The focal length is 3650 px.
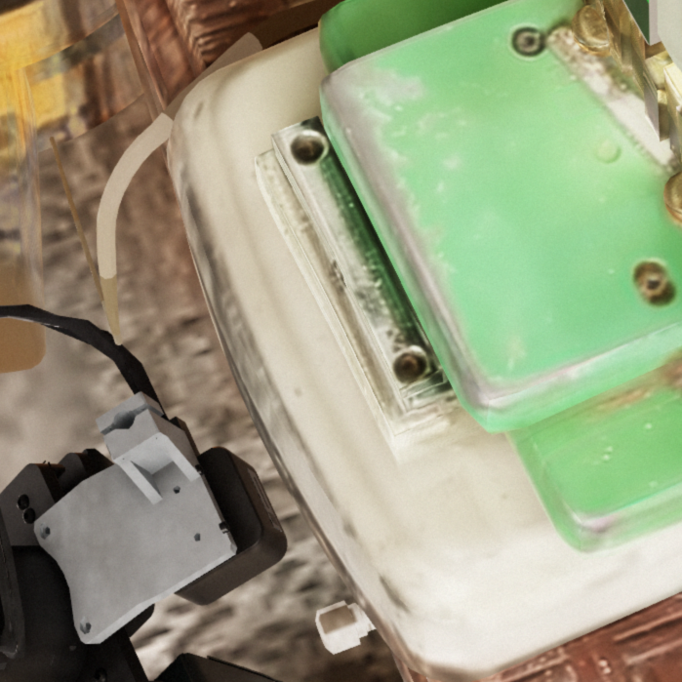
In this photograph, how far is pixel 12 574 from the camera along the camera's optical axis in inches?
49.70

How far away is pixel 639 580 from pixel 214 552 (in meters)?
0.26

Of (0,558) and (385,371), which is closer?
(385,371)

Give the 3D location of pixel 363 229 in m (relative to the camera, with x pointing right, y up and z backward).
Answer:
(0.006, 0.031, -1.031)

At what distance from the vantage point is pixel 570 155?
1.01 meters

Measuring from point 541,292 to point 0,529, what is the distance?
1.092 feet

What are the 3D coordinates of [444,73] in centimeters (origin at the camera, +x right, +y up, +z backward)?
(2.9, 7.5, -102.5)

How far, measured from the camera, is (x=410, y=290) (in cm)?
100.2

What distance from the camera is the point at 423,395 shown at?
39.94 inches

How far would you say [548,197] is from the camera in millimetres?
1005

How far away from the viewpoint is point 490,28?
1.03 m

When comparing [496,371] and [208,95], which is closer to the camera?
[496,371]

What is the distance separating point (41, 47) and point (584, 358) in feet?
1.94

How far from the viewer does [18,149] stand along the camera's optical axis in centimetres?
152.3

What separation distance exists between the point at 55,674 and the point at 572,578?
32.5 centimetres

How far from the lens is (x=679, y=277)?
3.248 ft

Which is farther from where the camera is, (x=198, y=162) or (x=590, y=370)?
(x=198, y=162)
